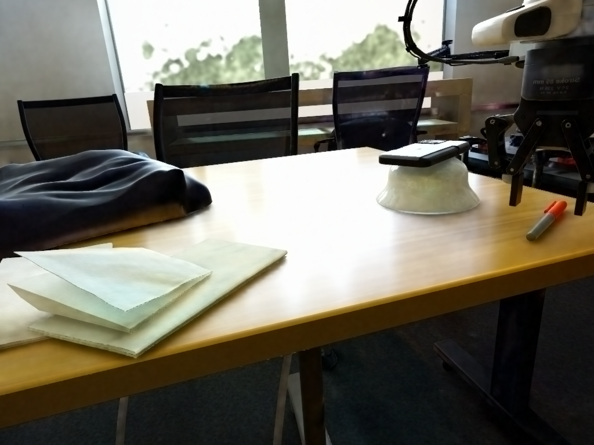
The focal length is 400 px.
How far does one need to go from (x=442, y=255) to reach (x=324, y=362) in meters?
1.034

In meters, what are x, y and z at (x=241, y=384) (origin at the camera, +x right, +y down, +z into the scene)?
(-0.181, 0.528, 1.312)

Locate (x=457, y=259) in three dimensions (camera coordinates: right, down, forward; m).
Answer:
(0.159, 0.037, 0.399)

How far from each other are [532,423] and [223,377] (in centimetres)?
90.2

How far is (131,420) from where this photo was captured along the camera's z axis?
1197mm

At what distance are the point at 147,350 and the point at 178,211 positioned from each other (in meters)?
0.317

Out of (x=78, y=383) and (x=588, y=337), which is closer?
(x=78, y=383)

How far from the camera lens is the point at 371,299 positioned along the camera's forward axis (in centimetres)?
33.7

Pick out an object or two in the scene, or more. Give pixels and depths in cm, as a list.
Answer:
- navy jacket (64, 203): 53.0 cm
- paper towel (139, 280): 33.6 cm
- pen (545, 223): 45.1 cm
- phone (440, 150): 54.8 cm

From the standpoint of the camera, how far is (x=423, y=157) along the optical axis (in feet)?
1.670

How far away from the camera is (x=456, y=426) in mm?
1101

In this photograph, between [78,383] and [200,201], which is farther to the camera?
[200,201]

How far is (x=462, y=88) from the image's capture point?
2.117 meters

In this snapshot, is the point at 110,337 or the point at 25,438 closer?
the point at 110,337

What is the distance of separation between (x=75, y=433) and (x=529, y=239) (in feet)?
4.247

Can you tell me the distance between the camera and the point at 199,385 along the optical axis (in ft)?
4.329

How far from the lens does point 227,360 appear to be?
304 mm

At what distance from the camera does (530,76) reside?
16.05 inches
